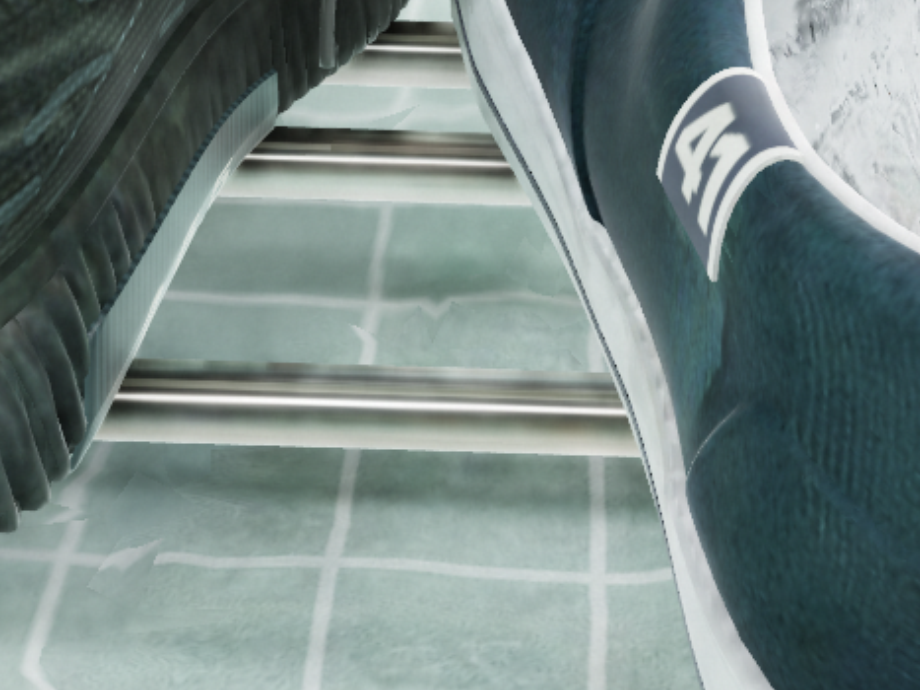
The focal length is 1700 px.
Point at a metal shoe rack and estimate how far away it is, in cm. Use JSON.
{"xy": [308, 389], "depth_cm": 22.9}
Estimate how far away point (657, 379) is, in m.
0.19
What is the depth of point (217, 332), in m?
0.35
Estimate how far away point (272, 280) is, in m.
0.37
